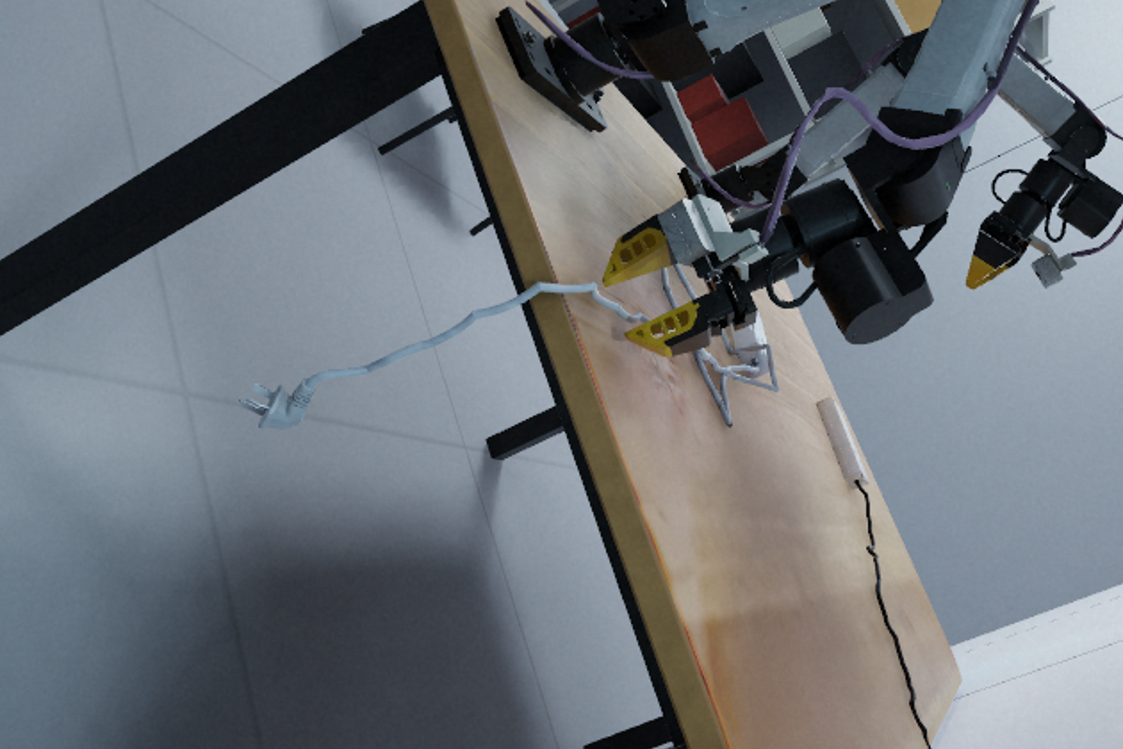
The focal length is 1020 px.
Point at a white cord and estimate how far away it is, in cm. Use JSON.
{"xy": [275, 412], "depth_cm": 76.6}
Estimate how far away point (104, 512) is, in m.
1.242
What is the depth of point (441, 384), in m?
2.224
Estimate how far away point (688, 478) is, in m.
0.818
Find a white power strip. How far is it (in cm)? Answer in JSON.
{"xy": [845, 446], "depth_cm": 168.6}
